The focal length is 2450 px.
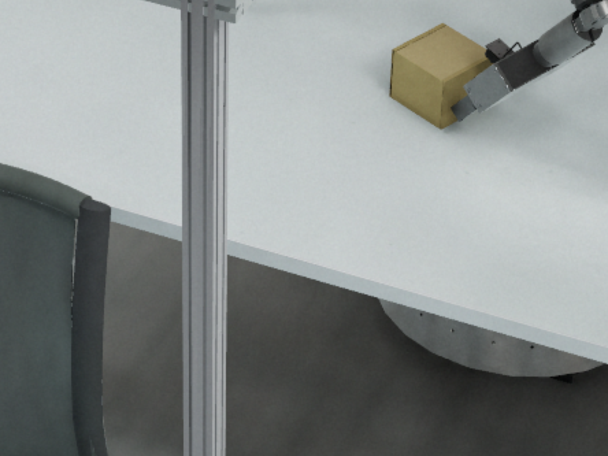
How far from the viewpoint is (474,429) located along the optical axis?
406.3cm

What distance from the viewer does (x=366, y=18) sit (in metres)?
3.61

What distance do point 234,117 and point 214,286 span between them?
5.088 ft

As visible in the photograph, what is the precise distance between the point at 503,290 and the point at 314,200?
0.984 ft

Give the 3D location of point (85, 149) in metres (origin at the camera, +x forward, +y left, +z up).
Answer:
(3.351, 0.299, 0.107)

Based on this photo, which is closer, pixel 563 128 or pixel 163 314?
pixel 563 128

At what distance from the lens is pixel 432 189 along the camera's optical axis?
10.835 ft

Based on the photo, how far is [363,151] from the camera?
11.038 feet

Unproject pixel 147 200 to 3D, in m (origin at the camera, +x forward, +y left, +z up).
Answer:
(3.268, 0.209, 0.037)

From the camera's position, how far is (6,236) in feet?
9.51

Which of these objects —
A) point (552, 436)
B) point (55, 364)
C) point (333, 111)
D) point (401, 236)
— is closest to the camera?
point (55, 364)

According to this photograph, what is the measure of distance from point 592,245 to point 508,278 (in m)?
0.13

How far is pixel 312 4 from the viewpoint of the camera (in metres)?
3.64

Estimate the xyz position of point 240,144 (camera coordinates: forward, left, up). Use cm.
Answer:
(336.9, 8.8, 11.5)

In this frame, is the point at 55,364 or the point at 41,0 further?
the point at 41,0

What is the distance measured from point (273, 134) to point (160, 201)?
214 millimetres

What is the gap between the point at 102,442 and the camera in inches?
116.17

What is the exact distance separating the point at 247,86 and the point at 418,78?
25.2 cm

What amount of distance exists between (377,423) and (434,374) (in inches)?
6.28

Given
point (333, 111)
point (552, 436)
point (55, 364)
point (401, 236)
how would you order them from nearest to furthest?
point (55, 364) → point (401, 236) → point (333, 111) → point (552, 436)

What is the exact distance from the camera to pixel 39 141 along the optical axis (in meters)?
3.36

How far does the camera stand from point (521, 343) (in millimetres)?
4023
